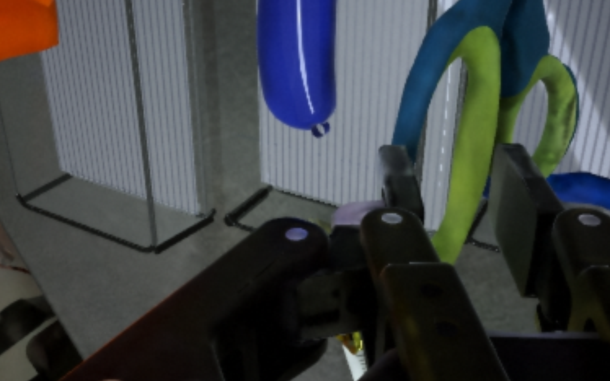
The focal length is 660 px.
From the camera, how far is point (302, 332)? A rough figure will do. The depth is 0.12 m.
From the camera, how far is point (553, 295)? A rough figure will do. The depth is 0.13 m.
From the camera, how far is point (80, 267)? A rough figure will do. The depth is 0.43 m.
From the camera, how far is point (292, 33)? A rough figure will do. The depth is 0.21 m.
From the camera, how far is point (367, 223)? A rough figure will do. The depth is 0.13 m.
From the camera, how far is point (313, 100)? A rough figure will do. The depth is 0.22 m.
